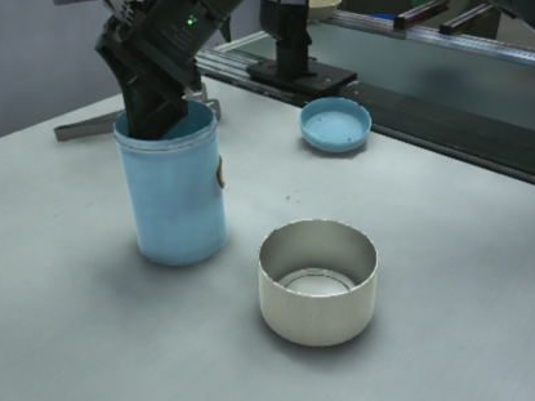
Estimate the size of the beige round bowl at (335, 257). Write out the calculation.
Real span ≈ 13.1 cm
Opposite edges: (318, 219), (318, 345)
Span in pixels = 345 - 219 = 126 px
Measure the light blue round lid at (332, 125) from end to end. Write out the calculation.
Real span ≈ 11.1 cm
Opposite edges: (300, 125), (370, 125)
Span in pixels = 370 - 300 = 70 px
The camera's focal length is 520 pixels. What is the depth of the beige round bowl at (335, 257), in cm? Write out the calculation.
Distance from the camera = focal length * real span / span in pixels = 520 * 13.1 / 126 = 54.1 cm
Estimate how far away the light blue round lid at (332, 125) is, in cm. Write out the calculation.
Distance from the camera = focal length * real span / span in pixels = 520 * 11.1 / 70 = 82.5 cm
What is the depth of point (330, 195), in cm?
70.6
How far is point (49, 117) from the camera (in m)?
1.013
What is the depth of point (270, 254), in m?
0.535
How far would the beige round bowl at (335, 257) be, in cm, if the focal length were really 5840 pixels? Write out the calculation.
Distance from the camera = focal length * real span / span in pixels = 5840 * 13.1 / 126 = 607.2 cm
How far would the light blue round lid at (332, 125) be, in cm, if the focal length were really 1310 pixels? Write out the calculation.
Distance from the camera = focal length * real span / span in pixels = 1310 * 11.1 / 70 = 207.7 cm
